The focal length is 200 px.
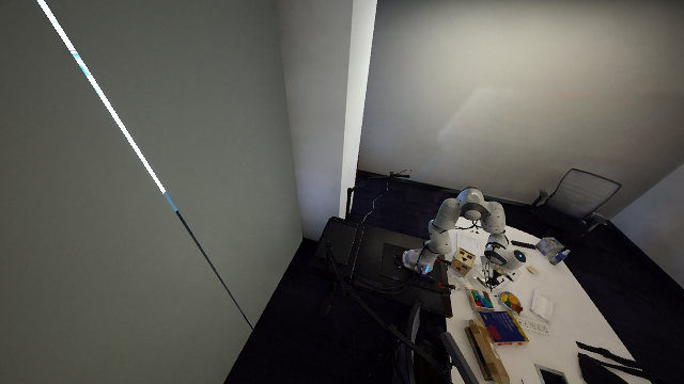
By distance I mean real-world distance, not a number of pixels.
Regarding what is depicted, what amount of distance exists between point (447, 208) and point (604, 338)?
5.049ft

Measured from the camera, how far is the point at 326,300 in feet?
6.801

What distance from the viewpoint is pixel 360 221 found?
10.174 ft

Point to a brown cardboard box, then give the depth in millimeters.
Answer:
[492, 363], 1128 millimeters

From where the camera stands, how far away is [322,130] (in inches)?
65.08

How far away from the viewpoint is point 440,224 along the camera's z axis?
1.171 metres

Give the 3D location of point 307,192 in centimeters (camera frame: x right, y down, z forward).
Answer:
(-37.4, 0.6, 214.0)

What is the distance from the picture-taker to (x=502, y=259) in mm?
1124

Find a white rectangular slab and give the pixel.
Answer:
(545, 302)

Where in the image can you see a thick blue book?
(512,334)

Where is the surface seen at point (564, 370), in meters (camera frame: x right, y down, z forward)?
(1.359, 1.091, 1.211)

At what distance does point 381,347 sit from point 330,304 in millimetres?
608

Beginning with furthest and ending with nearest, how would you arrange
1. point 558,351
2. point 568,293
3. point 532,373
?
point 568,293, point 558,351, point 532,373

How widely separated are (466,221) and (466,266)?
2.386 feet

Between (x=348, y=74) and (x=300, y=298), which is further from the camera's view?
(x=300, y=298)

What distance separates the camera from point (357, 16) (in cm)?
126.2

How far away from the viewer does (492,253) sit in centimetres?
113.4

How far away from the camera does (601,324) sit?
1.426 m

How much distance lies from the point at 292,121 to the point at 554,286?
256.9cm

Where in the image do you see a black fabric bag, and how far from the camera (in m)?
(592, 369), 1.189 m

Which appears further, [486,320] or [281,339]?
[281,339]
